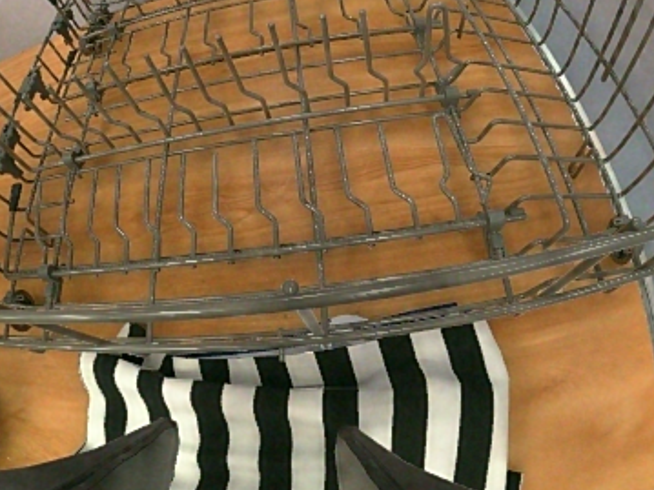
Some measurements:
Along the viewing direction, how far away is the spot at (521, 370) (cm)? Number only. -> 24.1
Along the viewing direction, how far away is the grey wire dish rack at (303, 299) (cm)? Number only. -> 10.4
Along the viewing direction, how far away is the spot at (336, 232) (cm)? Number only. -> 28.8
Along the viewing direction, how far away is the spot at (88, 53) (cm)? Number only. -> 38.4
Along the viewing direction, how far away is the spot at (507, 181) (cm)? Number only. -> 28.9
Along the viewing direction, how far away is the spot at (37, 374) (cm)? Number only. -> 26.4
